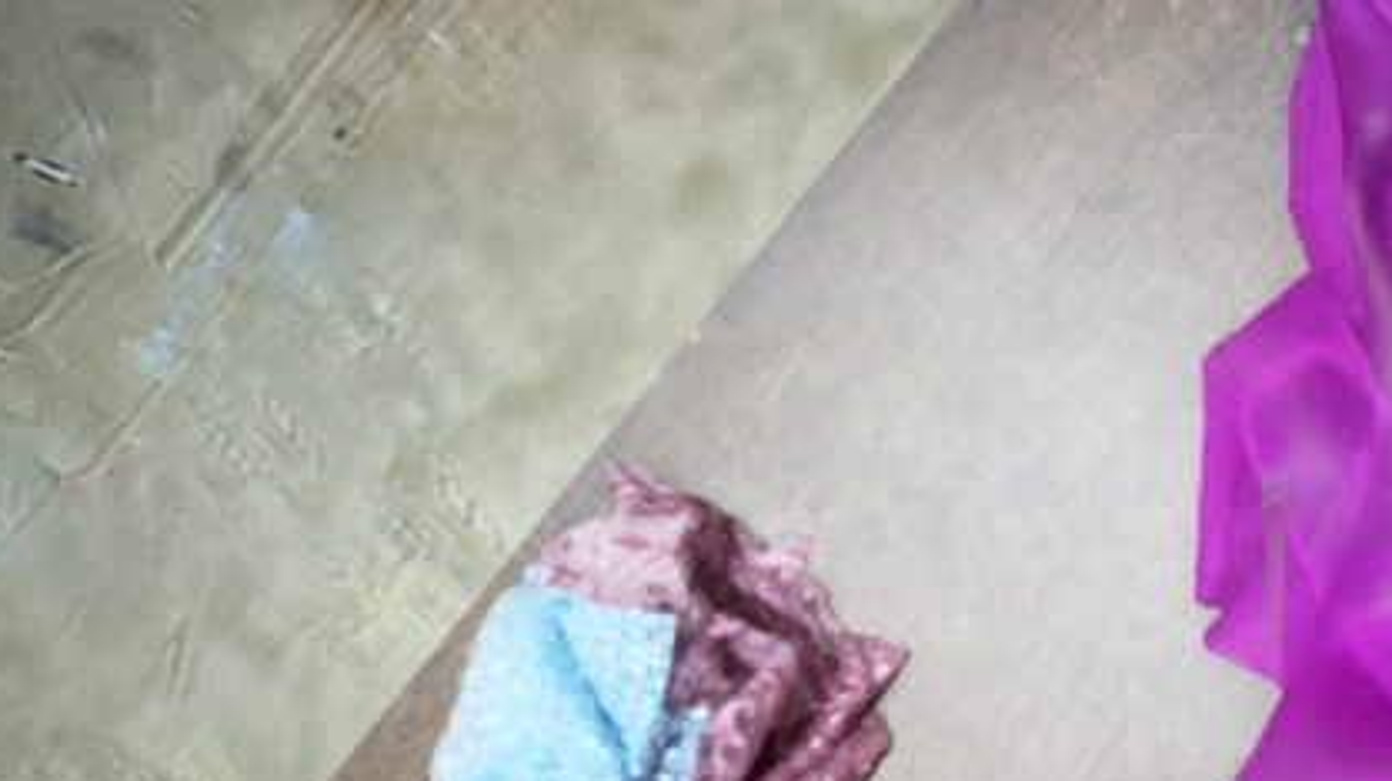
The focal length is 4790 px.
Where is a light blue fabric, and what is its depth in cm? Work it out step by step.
Location: (605, 749)
Endpoints: (450, 698), (700, 760)
Size in the image = √((700 - 450)² + (760 - 698)²) = 258 px
Actual size ≈ 18.7 cm
Depth = focal length × actual size / size in the image = 4790 × 18.7 / 258 = 347.2 cm
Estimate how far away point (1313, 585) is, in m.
3.24
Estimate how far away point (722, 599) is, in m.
3.40
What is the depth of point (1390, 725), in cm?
325.1
